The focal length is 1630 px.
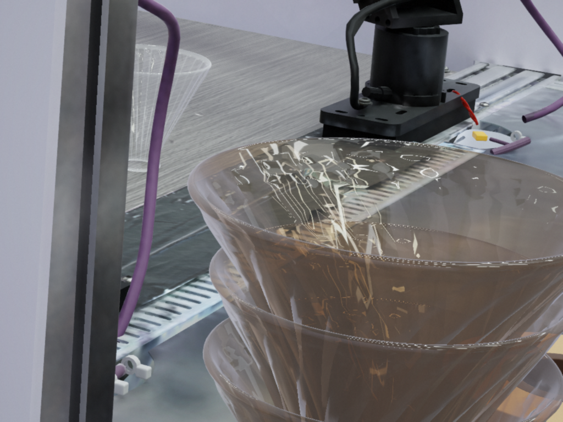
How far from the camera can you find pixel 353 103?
128.3 centimetres

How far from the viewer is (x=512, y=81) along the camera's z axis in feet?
5.242

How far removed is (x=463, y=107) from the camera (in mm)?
1421

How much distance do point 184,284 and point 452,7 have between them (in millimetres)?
502

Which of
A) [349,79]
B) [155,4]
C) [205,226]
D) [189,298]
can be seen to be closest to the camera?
[155,4]

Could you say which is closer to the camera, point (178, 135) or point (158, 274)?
point (158, 274)

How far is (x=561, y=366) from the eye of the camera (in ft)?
2.707

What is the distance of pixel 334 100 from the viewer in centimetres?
145.4

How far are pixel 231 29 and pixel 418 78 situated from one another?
0.424m

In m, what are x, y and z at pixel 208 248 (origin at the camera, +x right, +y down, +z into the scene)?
(-0.046, 0.024, 1.020)

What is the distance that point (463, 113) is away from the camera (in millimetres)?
1423

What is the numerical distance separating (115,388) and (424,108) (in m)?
0.604

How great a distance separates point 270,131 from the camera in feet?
4.366

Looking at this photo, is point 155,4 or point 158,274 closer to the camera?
point 155,4

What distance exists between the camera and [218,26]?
1.737 metres

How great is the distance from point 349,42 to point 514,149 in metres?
0.165

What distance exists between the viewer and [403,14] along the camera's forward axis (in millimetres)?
1342

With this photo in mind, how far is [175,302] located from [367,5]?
1.584 ft

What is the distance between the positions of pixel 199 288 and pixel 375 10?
1.383 feet

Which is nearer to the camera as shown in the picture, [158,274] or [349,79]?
[158,274]

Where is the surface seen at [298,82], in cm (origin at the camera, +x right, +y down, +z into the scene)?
(1.6, -12.0, 151.3)

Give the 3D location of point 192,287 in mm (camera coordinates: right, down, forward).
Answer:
(-52, 45, 958)

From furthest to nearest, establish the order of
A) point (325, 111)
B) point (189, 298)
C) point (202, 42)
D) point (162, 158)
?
point (202, 42) > point (325, 111) > point (162, 158) > point (189, 298)
